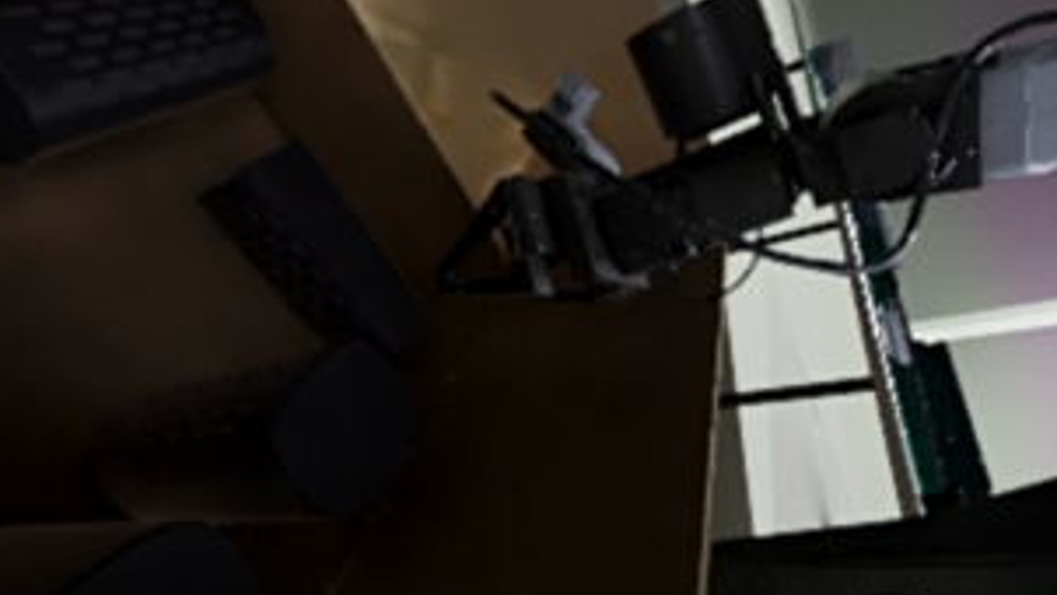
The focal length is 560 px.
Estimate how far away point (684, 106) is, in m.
0.289
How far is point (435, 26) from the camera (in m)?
0.486
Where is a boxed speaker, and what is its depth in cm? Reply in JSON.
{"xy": [299, 467], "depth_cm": 29.6}
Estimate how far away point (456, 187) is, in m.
0.561
